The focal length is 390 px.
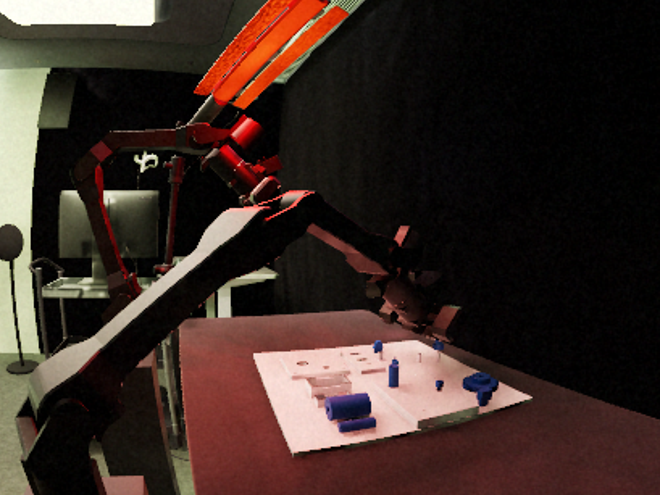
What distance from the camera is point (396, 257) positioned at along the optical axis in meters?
0.588

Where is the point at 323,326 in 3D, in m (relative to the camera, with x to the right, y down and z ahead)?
(-0.020, 0.215, 1.042)

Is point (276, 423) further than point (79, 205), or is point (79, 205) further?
point (79, 205)

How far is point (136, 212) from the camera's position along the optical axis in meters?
1.751

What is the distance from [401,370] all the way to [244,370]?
11.58 inches

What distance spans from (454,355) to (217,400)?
501 millimetres

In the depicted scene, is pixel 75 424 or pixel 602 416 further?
pixel 602 416

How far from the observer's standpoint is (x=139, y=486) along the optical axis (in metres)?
0.323

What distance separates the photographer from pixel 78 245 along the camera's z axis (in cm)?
164.3

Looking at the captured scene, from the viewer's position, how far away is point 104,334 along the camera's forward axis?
300 millimetres

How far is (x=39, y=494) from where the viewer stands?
226 mm

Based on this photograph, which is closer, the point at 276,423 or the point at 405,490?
the point at 405,490

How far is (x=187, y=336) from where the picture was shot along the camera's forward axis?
2.924ft

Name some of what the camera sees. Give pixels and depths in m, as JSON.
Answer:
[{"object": "large blue cylinder", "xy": [355, 410], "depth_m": 0.488}, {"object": "white task board", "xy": [307, 429], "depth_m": 0.465}]

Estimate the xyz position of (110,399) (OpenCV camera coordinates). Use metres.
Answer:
(-0.187, 0.123, 0.272)

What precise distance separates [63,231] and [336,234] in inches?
68.29

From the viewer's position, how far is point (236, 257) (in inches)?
14.85

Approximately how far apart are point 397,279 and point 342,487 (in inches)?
13.90
